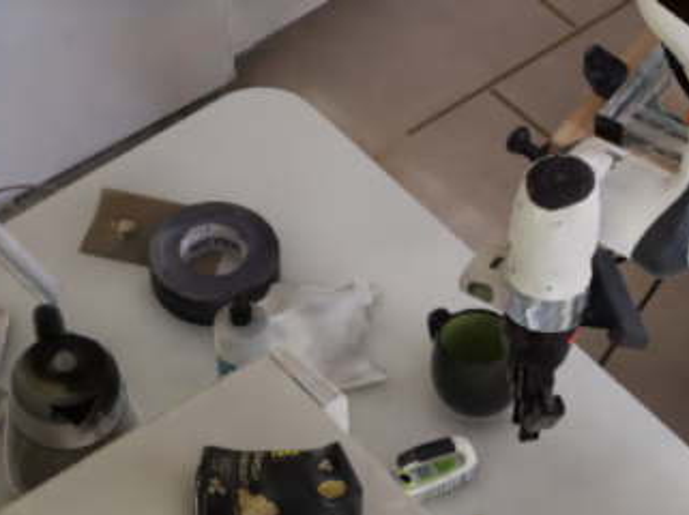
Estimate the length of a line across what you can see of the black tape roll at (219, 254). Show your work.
Actual size ≈ 15.9 cm
Endpoints: (152, 290), (272, 227)
Apparent size = √((272 - 152)² + (290 - 227)²) = 136 px
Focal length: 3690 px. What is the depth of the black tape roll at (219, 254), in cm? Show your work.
Distance from the camera = focal length × actual size / apparent size = 3690 × 15.9 / 136 = 431.4 cm
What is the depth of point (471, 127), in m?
5.527
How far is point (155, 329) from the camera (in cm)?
430.6
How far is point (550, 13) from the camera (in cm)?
567.3
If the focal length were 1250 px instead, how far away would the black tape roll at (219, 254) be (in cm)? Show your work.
Distance from the camera = focal length × actual size / apparent size = 1250 × 15.9 / 136 = 146.1 cm
